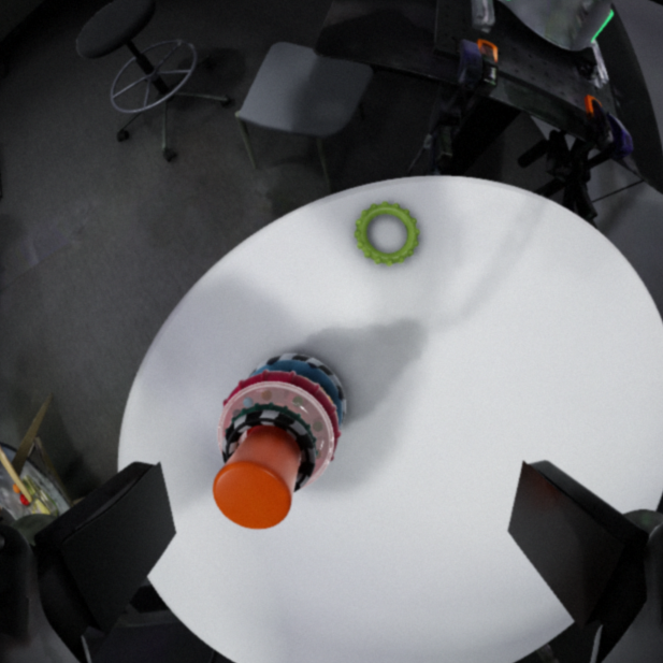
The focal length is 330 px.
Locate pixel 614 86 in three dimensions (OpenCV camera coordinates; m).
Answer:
(0.483, -0.421, 0.303)

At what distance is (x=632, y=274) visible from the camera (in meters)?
0.328

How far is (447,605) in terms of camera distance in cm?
34.8

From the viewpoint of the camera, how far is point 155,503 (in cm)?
6.1

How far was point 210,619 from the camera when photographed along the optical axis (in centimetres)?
35.2

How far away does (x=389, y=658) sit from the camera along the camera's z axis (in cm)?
35.4

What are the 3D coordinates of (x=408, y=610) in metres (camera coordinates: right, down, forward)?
(0.110, 0.402, 0.348)

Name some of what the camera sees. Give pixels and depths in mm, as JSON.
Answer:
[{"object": "high stool", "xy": [96, 43], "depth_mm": 648}, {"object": "ring holder", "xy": [250, 476], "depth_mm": 144}, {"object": "lime green ring", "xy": [376, 258], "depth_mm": 318}]

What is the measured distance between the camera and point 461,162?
2.192 feet

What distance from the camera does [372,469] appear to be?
1.112 feet

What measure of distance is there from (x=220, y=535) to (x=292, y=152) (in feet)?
4.886

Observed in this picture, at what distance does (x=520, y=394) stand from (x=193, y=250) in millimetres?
1420

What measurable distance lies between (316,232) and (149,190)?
149.7cm

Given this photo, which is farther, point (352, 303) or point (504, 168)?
point (504, 168)

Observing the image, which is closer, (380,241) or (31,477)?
(380,241)

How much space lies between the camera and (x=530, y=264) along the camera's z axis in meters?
0.329

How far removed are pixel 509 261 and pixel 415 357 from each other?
0.507ft

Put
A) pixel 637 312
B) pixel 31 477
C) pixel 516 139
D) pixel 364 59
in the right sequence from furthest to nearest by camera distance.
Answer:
pixel 516 139, pixel 31 477, pixel 637 312, pixel 364 59
